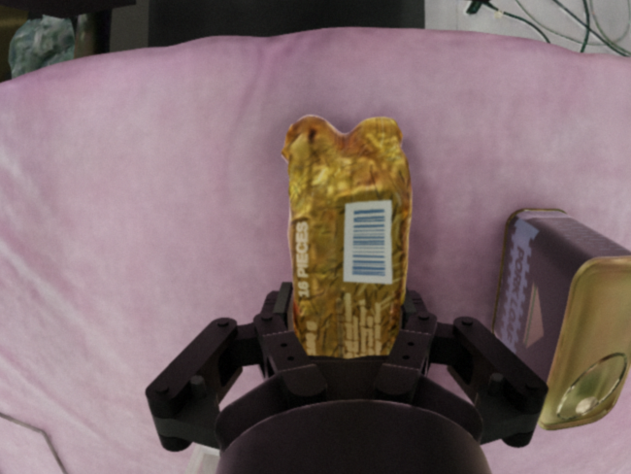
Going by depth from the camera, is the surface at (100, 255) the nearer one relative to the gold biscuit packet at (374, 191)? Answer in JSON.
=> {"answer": false}
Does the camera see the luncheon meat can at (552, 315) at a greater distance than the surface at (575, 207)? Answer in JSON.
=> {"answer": false}
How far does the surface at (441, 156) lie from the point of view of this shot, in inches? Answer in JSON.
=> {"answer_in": 8.5}
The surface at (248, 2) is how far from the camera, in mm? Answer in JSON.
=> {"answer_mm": 703}
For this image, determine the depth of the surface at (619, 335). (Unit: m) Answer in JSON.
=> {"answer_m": 0.151}
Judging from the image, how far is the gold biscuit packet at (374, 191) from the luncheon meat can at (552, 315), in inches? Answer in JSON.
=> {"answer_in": 3.9}
